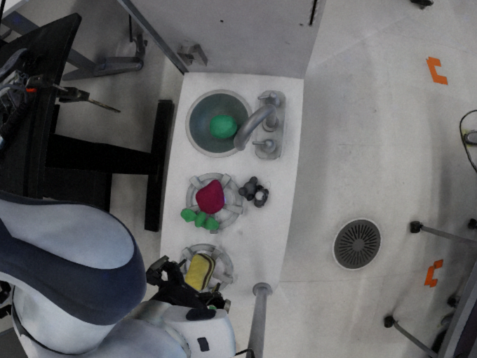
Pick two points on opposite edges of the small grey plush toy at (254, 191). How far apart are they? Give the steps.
Actual size ≈ 5.9 cm
Endpoints: (245, 183), (265, 202)
Apparent size = √((265 - 245)² + (202 - 183)²) = 28 px
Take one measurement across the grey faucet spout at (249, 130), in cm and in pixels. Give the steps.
Actual size ≈ 9.2 cm
Endpoints: (233, 143), (276, 109)
Apparent size = √((276 - 233)² + (143 - 109)²) = 55 px
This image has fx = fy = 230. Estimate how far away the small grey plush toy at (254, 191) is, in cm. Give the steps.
Depth = focal length · actual size / apparent size = 230 · 5.9 / 28 = 48.5 cm
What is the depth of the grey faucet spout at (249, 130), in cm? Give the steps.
Depth = focal length · actual size / apparent size = 230 · 9.2 / 55 = 38.5 cm
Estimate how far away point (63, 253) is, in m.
0.097
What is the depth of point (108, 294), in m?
0.103
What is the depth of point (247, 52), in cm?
43.6
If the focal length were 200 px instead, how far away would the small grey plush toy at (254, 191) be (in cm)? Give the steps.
Depth = focal length · actual size / apparent size = 200 · 5.9 / 28 = 42.1 cm
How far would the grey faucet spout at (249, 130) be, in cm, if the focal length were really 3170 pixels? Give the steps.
Depth = focal length · actual size / apparent size = 3170 · 9.2 / 55 = 530.3 cm
